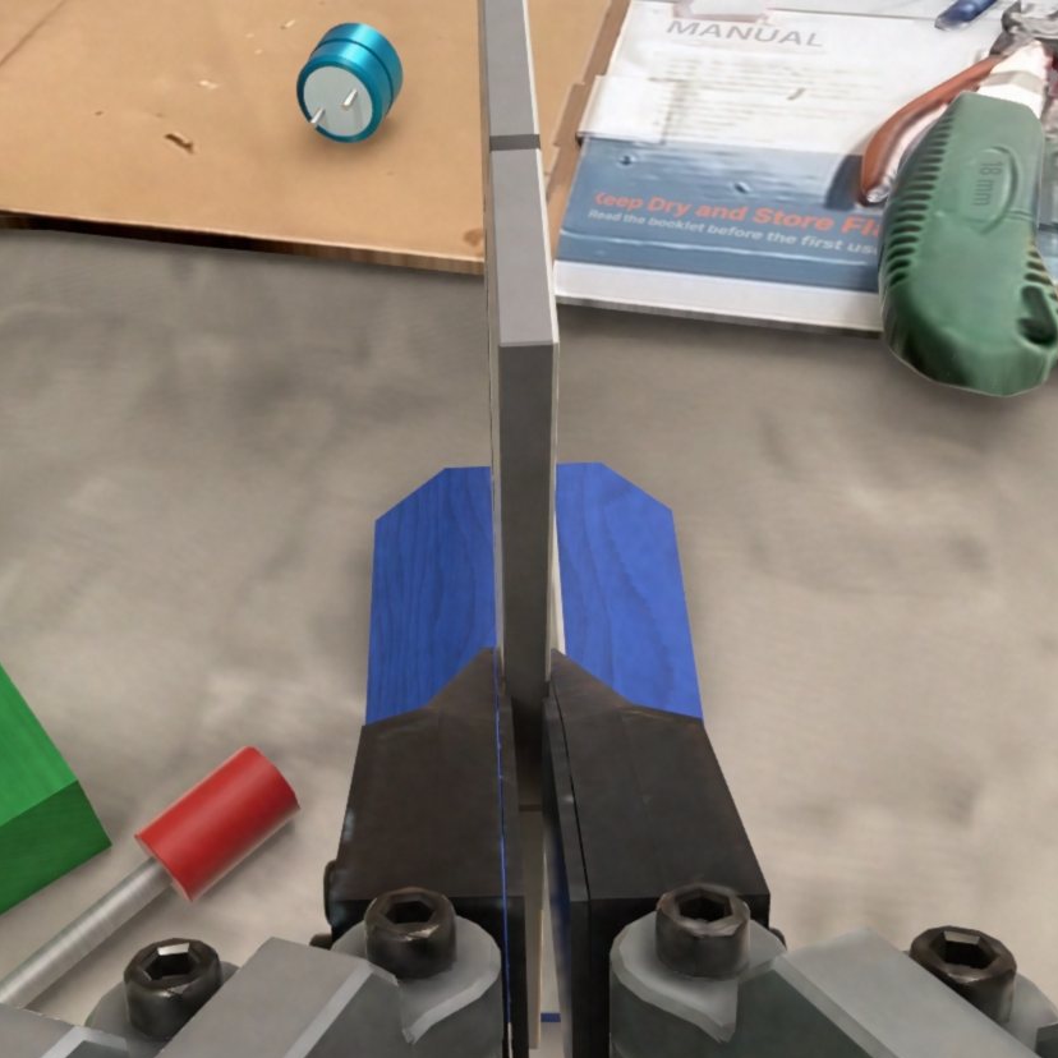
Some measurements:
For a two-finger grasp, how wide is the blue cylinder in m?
0.027

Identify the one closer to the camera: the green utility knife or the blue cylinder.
green utility knife

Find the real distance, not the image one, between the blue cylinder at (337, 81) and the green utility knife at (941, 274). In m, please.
0.176

